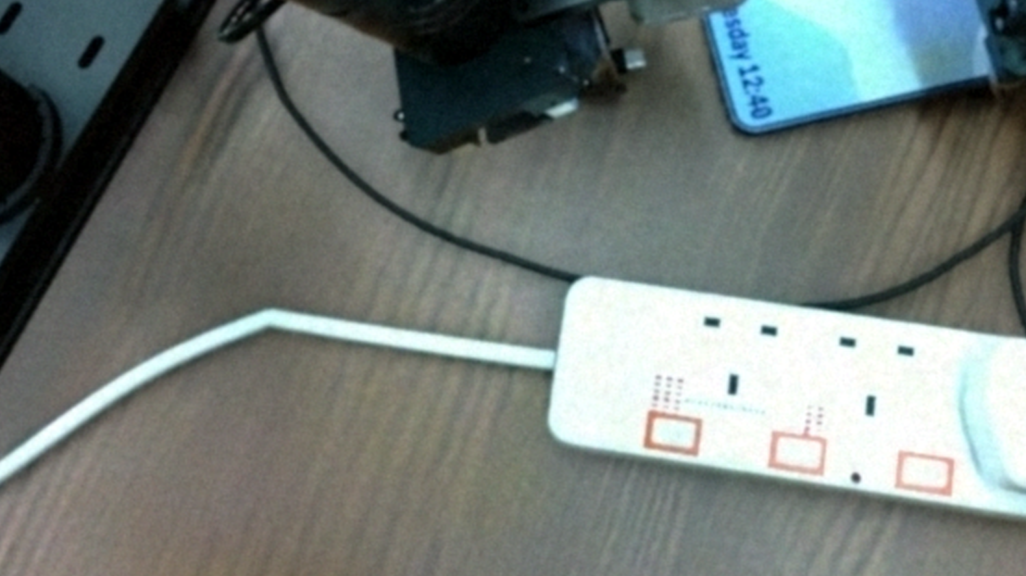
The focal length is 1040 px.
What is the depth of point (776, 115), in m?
0.445
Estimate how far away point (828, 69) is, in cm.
45.0
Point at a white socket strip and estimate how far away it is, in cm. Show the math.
Position in the image: (778, 376)
Edge pixels: (812, 488), (839, 313)
Apparent size = √((839 − 812)² + (488 − 313)²) = 177 px
Real size ≈ 6.7 cm
Distance from the camera = focal length × real size ÷ apparent size = 1040 × 6.7 ÷ 177 = 39.4 cm
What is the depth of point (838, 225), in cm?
44.2
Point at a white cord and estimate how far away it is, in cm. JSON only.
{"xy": [6, 467], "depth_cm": 41.3}
